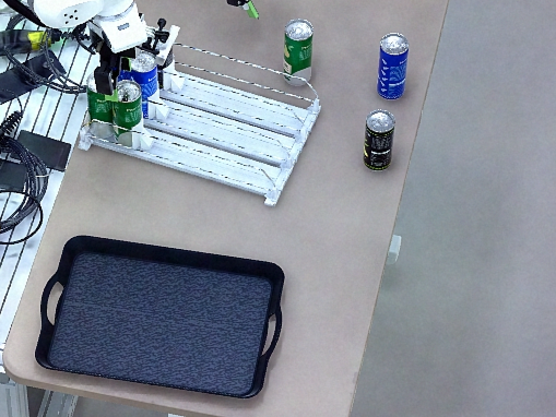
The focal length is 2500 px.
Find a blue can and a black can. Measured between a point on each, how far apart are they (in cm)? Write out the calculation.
Blue can: at (398, 61), depth ~ 453.9 cm
Black can: at (382, 119), depth ~ 445.0 cm
Difference across the image ~ 11.2 cm
Depth difference = 453.9 - 445.0 = 8.9 cm
Straight-line distance = sqrt(difference across the image**2 + depth difference**2) = sqrt(11.2**2 + 8.9**2) = 14.3 cm
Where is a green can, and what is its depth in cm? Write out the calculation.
Location: (298, 49)
Edges: (284, 48), (312, 50)
Size in pixels = sqrt((312 - 284)**2 + (50 - 48)**2) = 28 px
Physical size ~ 5.2 cm
Depth = focal length * physical size / size in pixels = 2500 * 5.2 / 28 = 464.3 cm
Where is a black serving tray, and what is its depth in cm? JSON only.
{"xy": [139, 308], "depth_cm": 432.4}
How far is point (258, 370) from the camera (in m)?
4.236
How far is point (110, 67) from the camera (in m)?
4.336
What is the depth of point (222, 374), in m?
4.236
